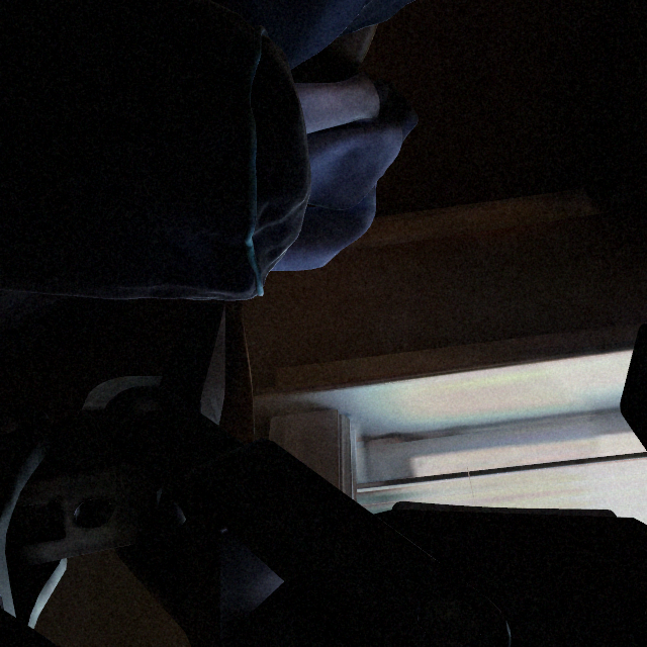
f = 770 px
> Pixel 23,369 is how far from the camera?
I'd say 51.9 centimeters.
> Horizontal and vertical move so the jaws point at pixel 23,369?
The offset is 21.9 centimeters left and 17.7 centimeters down.
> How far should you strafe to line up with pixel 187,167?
8.3 centimeters left, roughly.
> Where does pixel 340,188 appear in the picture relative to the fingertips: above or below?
Pixel 340,188 appears above the fingertips in the picture.
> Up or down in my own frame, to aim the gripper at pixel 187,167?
In gripper coordinates, pointing straight at pixel 187,167 requires the gripper to move down.
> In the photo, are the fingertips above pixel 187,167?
No.
